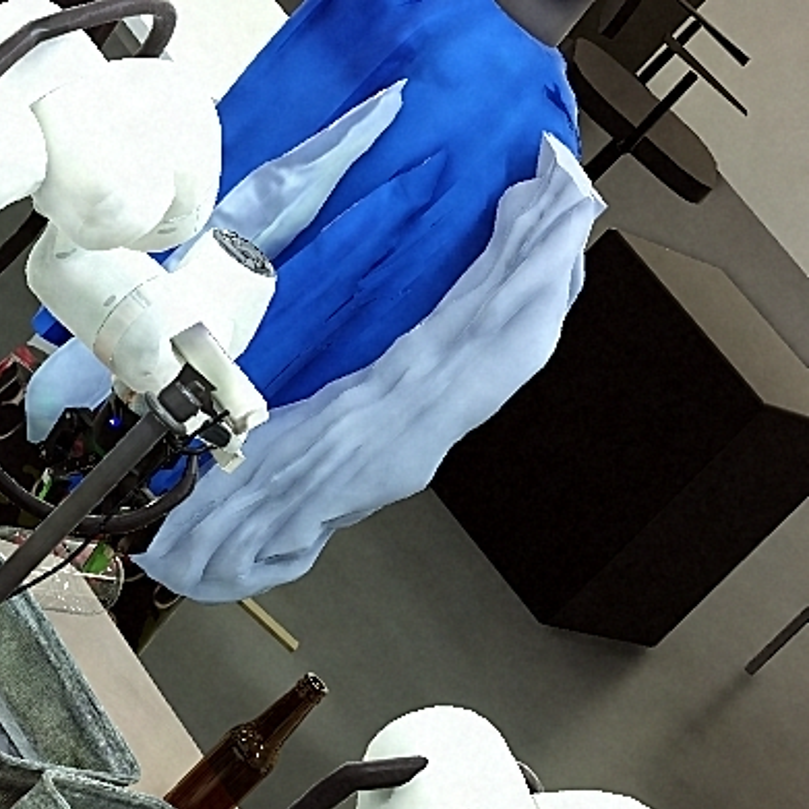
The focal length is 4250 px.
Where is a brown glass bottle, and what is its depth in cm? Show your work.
Pixel: (218, 768)
Edges: (229, 728), (272, 771)
Apparent size = √((272 - 229)² + (771 - 728)²) = 61 px
True size ≈ 5.5 cm
Distance from the camera = focal length · true size / apparent size = 4250 · 5.5 / 61 = 383.2 cm
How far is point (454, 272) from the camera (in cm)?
421.9
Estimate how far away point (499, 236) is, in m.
4.15
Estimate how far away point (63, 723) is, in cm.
373.7
